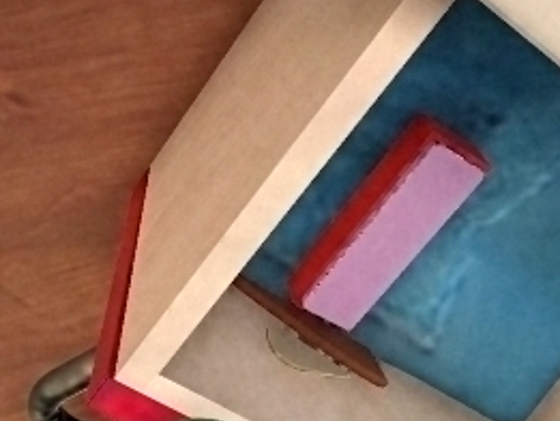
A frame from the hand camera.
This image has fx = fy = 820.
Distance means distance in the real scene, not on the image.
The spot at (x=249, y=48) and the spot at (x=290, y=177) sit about 6.6cm from each other.
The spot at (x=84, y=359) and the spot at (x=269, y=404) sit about 6.3cm from each other.
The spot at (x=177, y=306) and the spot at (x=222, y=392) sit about 2.4cm from each other.
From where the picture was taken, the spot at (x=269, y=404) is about 15.9cm away.
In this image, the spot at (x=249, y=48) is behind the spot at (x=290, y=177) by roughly 5.7cm.
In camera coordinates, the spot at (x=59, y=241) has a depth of 22.9cm.
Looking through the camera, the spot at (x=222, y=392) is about 15.2cm away.
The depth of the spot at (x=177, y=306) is 13.8cm.
